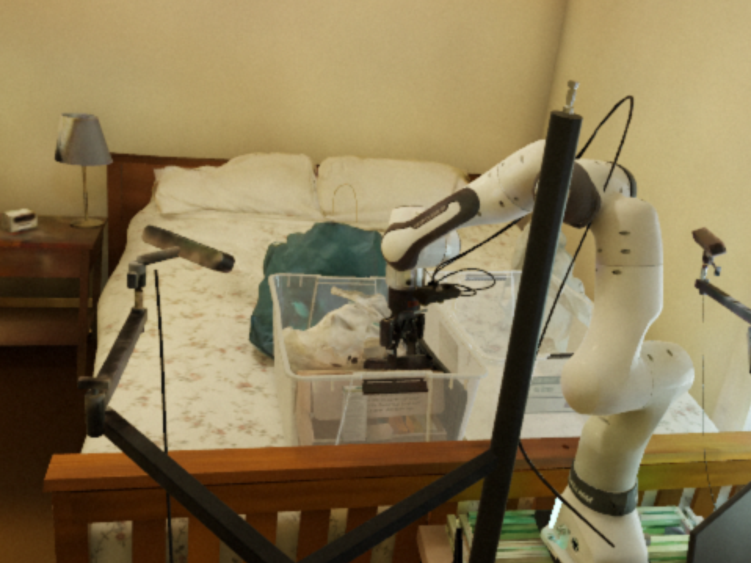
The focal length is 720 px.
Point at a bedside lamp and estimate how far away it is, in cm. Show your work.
Location: (90, 143)
Opposite edges: (83, 113), (83, 228)
Size in the image = 228 - 113 = 115 px
True size ≈ 48.2 cm
Depth = focal length × true size / size in the image = 720 × 48.2 / 115 = 301.8 cm
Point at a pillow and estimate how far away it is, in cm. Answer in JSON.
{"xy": [192, 198], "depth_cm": 278.5}
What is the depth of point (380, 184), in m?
3.002
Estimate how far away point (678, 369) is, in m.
1.199
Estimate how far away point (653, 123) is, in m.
2.522
